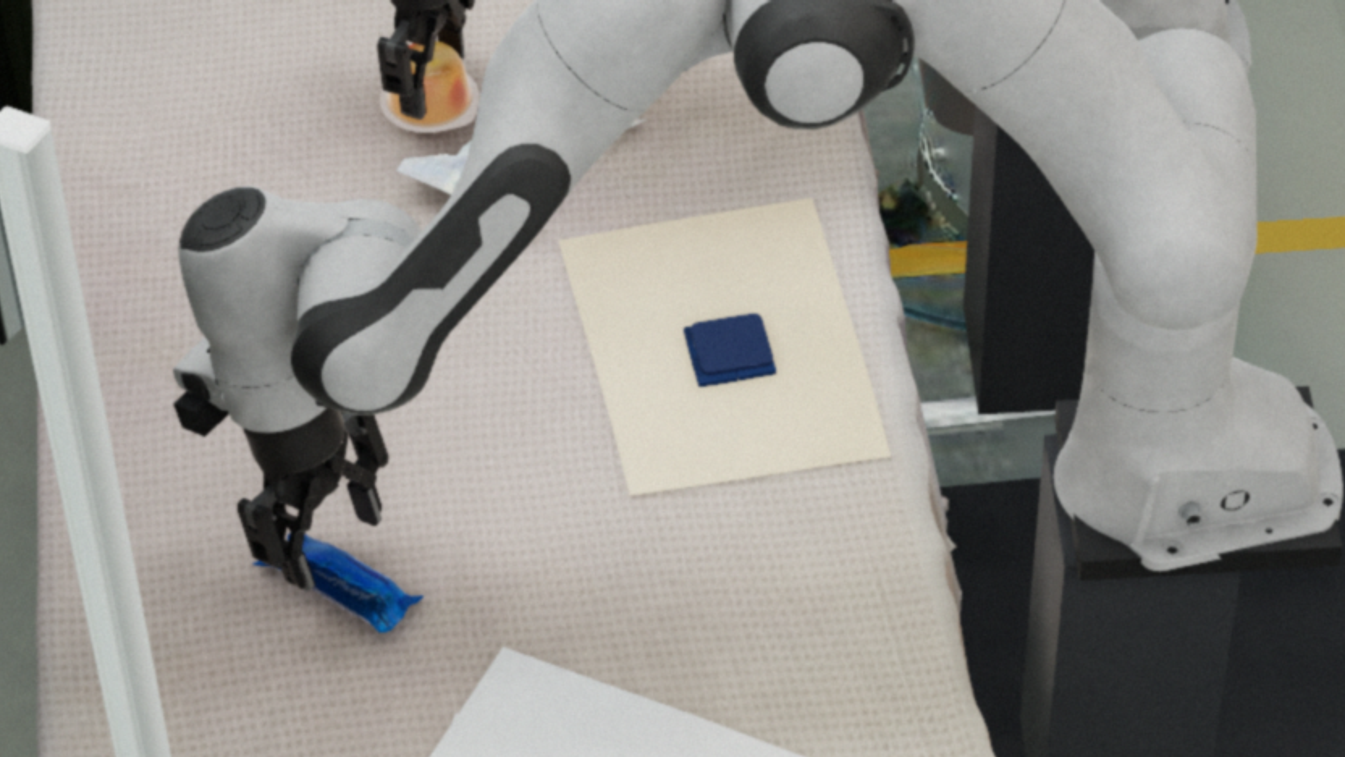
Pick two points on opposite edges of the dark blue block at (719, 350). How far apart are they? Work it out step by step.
Physical size ≈ 6.6 cm
Opposite edges: (690, 356), (769, 342)
Size in pixels = √((769 − 690)² + (356 − 342)²) = 80 px
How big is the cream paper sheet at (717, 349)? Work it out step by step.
Physical size ≈ 21.8 cm
Opposite edges: (599, 383), (848, 313)
Size in pixels = √((848 − 599)² + (383 − 313)²) = 259 px
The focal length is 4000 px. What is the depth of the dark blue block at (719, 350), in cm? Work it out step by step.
Depth = focal length × physical size ÷ size in pixels = 4000 × 6.6 ÷ 80 = 330.0 cm
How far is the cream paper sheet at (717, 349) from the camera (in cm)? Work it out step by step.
Depth = focal length × physical size ÷ size in pixels = 4000 × 21.8 ÷ 259 = 336.7 cm
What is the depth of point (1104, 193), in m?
2.835
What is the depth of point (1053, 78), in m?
2.788
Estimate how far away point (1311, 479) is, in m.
3.117
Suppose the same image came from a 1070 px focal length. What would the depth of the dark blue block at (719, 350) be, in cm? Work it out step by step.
Depth = focal length × physical size ÷ size in pixels = 1070 × 6.6 ÷ 80 = 88.3 cm
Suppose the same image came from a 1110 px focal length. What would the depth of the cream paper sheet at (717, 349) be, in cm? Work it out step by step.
Depth = focal length × physical size ÷ size in pixels = 1110 × 21.8 ÷ 259 = 93.4 cm
